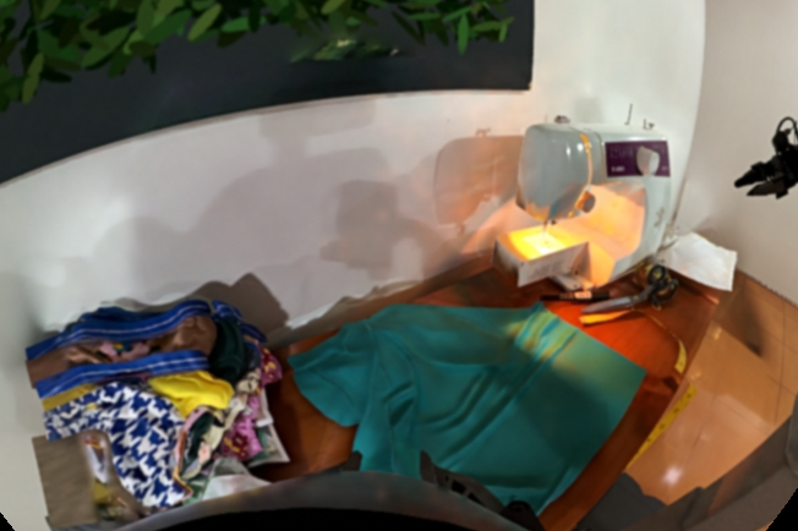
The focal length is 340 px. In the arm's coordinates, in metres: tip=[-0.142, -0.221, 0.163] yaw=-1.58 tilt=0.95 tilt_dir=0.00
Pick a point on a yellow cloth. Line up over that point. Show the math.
Yellow cloth: at (176, 390)
Where the gripper would land: (390, 530)
Offset right in the picture ≈ -0.203 m
Offset up in the picture ≈ 0.080 m
Picture right, in the arm's axes = (cos(yaw), sin(yaw)) = (cos(-1.58), sin(-1.58)) = (-0.009, -1.000)
Picture up, in the arm's axes = (-sin(yaw), cos(yaw)) = (1.000, -0.009)
Move = offset right * picture right + offset up * picture up = -0.203 * (-0.009, -1.000) + 0.080 * (1.000, -0.009) = (0.082, 0.202) m
Target = tip + move = (-0.142, -0.221) + (0.082, 0.202) = (-0.060, -0.019) m
Length of the move = sqrt(0.082^2 + 0.202^2) = 0.218 m
Lined up to begin with (within 0.02 m)? 0.218 >= 0.02, so no
